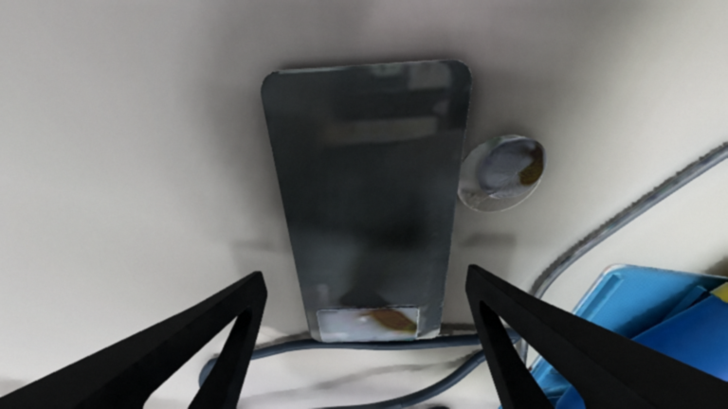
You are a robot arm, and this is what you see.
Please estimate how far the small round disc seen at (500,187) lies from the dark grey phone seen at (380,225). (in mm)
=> 51 millimetres
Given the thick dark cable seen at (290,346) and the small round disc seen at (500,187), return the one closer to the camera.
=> the small round disc
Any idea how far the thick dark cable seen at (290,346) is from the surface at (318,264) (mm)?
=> 68 millimetres
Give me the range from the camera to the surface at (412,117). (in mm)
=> 95 millimetres
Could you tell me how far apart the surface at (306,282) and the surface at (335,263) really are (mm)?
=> 20 millimetres
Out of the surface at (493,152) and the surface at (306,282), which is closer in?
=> the surface at (493,152)
